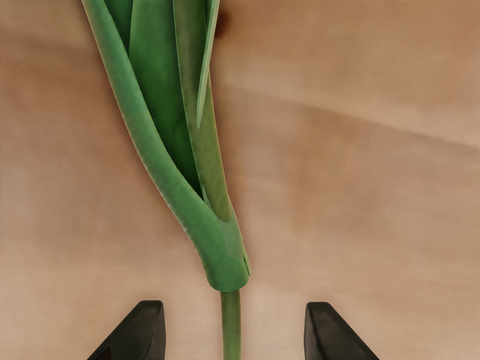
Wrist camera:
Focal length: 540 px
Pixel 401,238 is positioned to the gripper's right.
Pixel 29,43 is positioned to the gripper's left.
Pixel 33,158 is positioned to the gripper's left.
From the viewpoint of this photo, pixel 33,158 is 4 in away.
